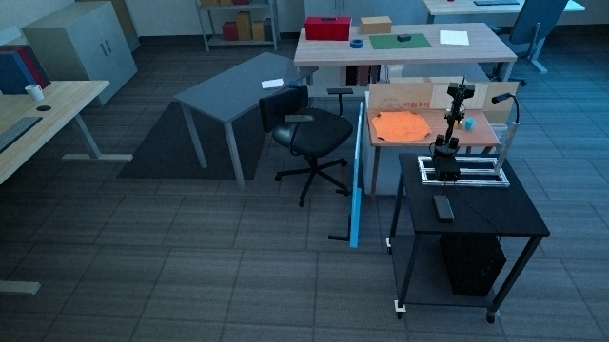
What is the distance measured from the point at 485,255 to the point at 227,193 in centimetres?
184.8

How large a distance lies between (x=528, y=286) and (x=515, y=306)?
176 millimetres

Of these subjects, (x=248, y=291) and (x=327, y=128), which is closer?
(x=248, y=291)

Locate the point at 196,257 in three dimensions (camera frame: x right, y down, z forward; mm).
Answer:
(-714, 575, 2282)

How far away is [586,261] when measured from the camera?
211.2cm

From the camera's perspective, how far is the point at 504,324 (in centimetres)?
185.1

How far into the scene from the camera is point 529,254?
1486 mm

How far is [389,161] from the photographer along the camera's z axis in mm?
2366

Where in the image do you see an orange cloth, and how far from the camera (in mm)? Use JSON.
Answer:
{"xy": [396, 124], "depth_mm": 1974}

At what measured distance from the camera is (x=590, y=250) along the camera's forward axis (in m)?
2.17

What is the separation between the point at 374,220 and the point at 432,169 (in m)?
0.85

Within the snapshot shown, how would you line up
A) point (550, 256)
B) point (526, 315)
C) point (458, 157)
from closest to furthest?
1. point (458, 157)
2. point (526, 315)
3. point (550, 256)

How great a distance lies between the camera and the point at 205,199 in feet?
8.84

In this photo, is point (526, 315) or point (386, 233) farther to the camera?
point (386, 233)

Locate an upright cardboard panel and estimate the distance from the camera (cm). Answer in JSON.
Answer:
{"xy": [423, 94], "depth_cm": 203.7}

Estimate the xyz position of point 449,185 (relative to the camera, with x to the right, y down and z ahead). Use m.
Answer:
(0.677, 0.069, 1.611)

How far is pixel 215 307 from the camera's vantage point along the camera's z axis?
201.0 centimetres

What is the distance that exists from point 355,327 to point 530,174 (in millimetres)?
1914

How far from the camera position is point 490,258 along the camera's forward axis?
63.46 inches
